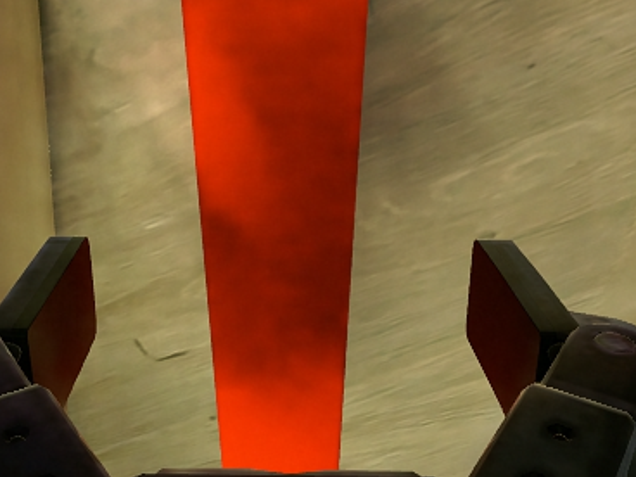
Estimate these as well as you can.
In the real scene, the red-orange block at <294, 209> and the spot at <125, 280> are separated by 310 millimetres, point to point.
How much farther the spot at <358, 439> is than the spot at <527, 61> from the camera: 174 millimetres.
Seen from the camera, the red-orange block at <294, 209> lies at a depth of 218 millimetres.
The depth of the spot at <453, 346> minus the depth of the spot at <52, 258> comes out to 417 millimetres.
Seen from the camera, the spot at <502, 4> lies at a depth of 407 millimetres.
The estimated depth of the spot at <125, 280> from the camera is 500 millimetres.
